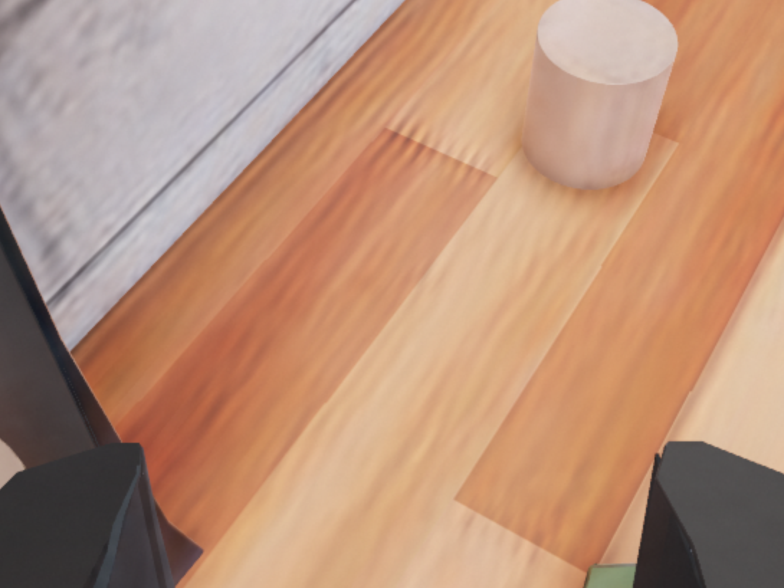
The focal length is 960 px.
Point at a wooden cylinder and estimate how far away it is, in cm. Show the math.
Pixel: (584, 51)
Edges: (530, 74), (660, 106)
Size in the image = √((660 − 530)² + (106 − 74)²) = 134 px
Actual size ≈ 2.8 cm
Distance = focal length × actual size ÷ size in the image = 960 × 2.8 ÷ 134 = 20.1 cm
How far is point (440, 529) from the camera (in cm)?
17.0
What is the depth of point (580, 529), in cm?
17.0
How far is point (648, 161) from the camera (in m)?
0.22
